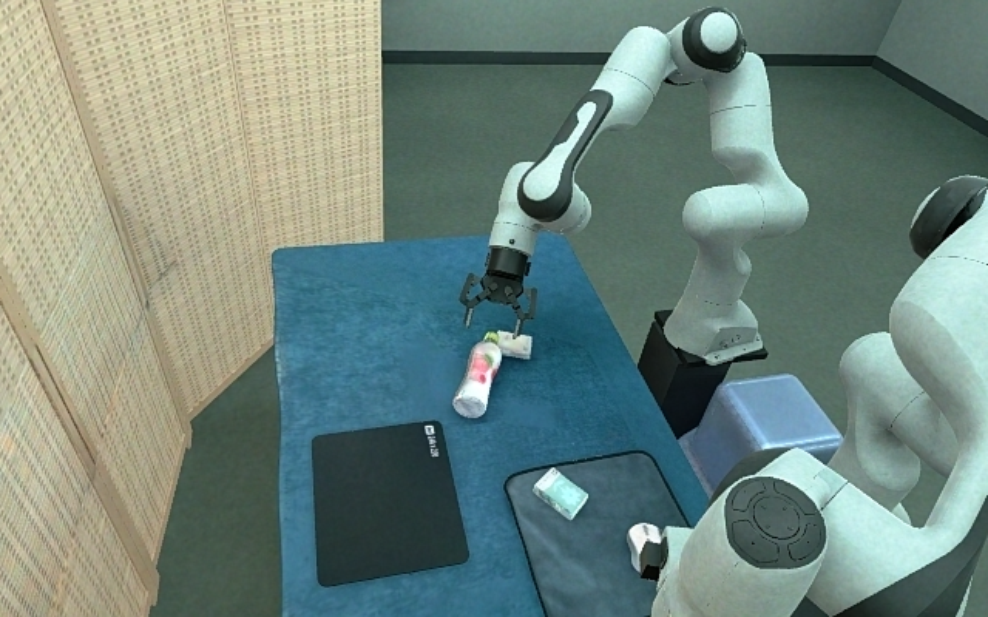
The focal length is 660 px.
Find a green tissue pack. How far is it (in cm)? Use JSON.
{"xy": [564, 503], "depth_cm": 112.9}
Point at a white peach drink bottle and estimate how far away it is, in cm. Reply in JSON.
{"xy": [476, 370], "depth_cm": 129.4}
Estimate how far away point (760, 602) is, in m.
0.462
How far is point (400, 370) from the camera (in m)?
1.356
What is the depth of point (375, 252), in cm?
164.8
